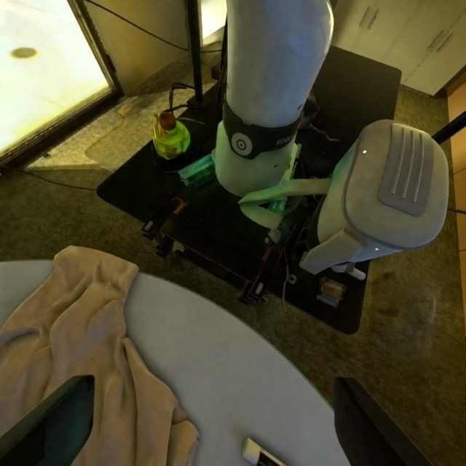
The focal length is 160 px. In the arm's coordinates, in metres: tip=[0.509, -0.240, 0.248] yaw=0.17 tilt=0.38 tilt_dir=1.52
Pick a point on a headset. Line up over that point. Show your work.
Headset: pixel (357, 224)
Going straight down, the gripper lands at: (217, 318)
Offset right in the picture ≈ 0.126 m
Offset up in the picture ≈ 0.094 m
Picture right, in the arm's axes = (cos(yaw), sin(yaw)) = (cos(0.17), sin(0.17)) = (0.986, 0.169)
Picture up, in the arm's axes = (-sin(yaw), cos(yaw)) = (-0.169, 0.986)
Move = offset right * picture right + offset up * picture up = 0.126 * (0.986, 0.169) + 0.094 * (-0.169, 0.986) = (0.108, 0.114) m
New position = tip + move = (0.509, -0.240) + (0.108, 0.114) = (0.617, -0.126) m
Length of the move = sqrt(0.108^2 + 0.114^2) = 0.157 m
Lined up before the move (within 0.02 m)? 0.157 >= 0.02, so no
